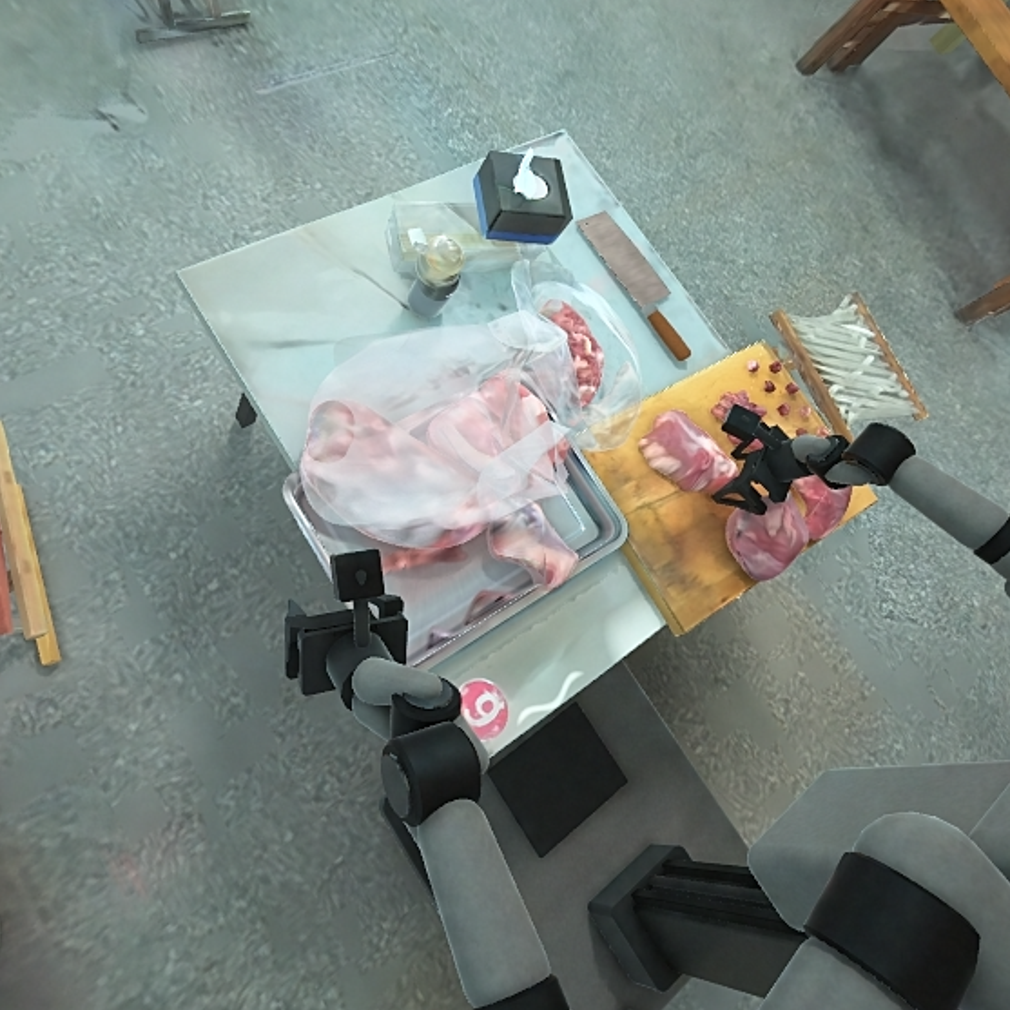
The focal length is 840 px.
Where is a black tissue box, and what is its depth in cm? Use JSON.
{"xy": [492, 176], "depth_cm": 128.3}
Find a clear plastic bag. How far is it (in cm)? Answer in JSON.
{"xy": [417, 452], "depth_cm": 109.8}
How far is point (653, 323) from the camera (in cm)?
142.6
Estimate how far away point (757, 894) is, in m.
1.029
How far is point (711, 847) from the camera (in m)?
1.375
